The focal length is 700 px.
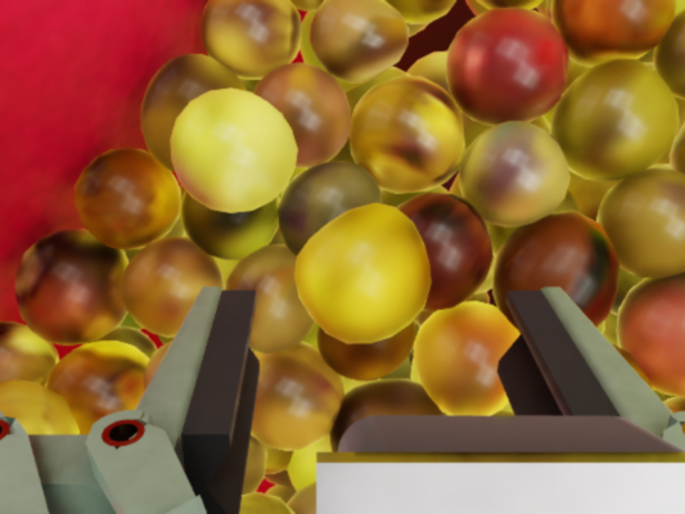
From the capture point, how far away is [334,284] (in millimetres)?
173

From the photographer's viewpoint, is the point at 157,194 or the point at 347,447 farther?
the point at 157,194

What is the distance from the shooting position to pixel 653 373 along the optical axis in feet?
0.672

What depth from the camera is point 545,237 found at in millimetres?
203

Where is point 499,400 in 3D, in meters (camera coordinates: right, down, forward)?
(0.045, 0.042, 0.204)

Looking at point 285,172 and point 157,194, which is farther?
point 157,194

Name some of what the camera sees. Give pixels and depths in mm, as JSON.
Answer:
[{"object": "jujube", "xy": [370, 284], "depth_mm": 172}]

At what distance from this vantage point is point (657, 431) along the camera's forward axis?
109mm

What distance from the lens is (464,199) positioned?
21.2cm

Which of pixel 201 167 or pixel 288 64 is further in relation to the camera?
pixel 288 64

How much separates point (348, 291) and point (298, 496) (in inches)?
3.38

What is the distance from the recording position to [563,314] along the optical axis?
0.470ft

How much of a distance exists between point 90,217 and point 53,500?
0.127 metres

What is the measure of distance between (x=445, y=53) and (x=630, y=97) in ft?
0.252

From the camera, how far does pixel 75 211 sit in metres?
0.227

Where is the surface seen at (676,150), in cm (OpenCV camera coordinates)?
(10.0, -3.2, 21.1)

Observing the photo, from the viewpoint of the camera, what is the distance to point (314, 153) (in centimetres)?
20.9

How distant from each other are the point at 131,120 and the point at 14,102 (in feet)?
0.172
